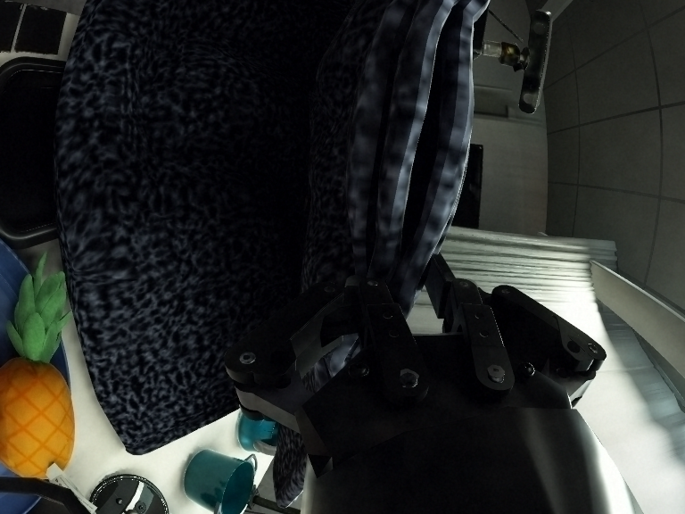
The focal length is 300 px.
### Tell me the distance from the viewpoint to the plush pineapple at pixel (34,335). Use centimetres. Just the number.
12.3

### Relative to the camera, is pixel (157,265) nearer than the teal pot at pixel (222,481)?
yes

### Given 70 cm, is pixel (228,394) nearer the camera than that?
yes

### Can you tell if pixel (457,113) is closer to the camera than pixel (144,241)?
yes

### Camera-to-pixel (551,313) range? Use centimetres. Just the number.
9.8

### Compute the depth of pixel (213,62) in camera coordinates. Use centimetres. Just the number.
22.8

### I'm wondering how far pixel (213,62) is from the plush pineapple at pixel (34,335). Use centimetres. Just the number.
28.3

